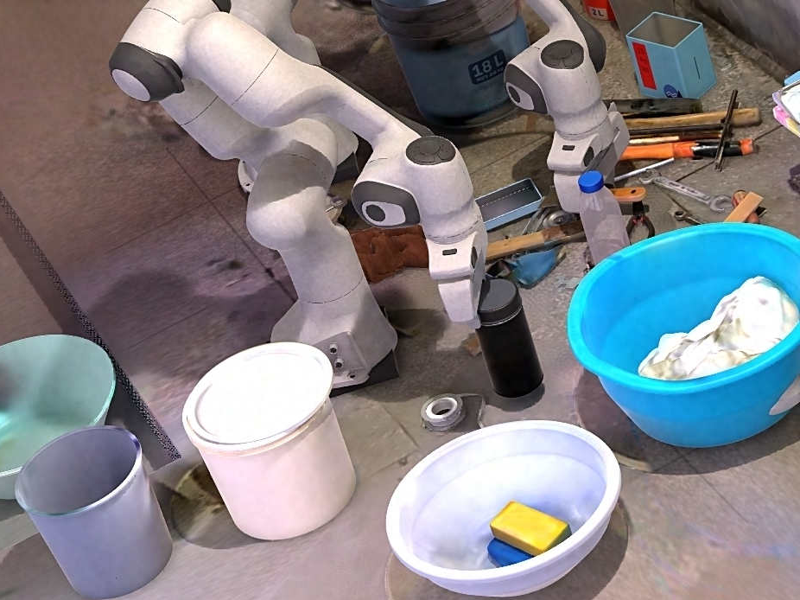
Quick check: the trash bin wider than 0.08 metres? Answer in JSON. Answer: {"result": true}
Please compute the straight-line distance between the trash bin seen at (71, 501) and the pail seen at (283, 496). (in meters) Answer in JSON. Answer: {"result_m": 0.36}
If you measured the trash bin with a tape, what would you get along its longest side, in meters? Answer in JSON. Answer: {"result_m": 0.26}
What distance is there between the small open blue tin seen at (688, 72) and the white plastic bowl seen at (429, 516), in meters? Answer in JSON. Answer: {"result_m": 1.10}
